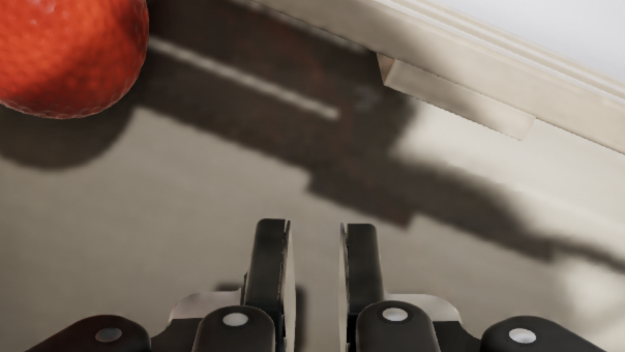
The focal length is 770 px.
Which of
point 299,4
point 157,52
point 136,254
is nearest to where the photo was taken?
point 299,4

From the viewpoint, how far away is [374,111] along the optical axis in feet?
0.657

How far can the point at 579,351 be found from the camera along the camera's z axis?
111 mm

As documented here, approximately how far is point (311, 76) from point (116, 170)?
0.059 metres

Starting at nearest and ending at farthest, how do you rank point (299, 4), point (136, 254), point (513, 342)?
1. point (513, 342)
2. point (299, 4)
3. point (136, 254)

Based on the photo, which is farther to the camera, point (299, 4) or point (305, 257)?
point (305, 257)

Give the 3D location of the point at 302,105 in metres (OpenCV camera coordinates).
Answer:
(-0.003, -0.018, 0.200)

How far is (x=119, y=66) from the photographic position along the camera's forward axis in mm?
170

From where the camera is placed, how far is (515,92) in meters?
0.148

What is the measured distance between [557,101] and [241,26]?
0.271 feet

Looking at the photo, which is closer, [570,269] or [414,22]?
[414,22]

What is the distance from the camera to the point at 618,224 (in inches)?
8.26

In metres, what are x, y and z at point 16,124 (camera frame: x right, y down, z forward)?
(-0.078, -0.014, 0.205)

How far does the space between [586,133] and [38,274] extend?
0.154 metres

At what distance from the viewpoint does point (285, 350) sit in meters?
0.132

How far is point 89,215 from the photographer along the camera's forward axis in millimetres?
213

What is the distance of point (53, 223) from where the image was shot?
21.5cm

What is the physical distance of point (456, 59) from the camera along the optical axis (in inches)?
5.74

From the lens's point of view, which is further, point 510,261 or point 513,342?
point 510,261

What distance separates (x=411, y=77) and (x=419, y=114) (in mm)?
54

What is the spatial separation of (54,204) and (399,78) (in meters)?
0.113

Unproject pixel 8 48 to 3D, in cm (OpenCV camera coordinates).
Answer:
(-6.2, -2.6, 15.8)
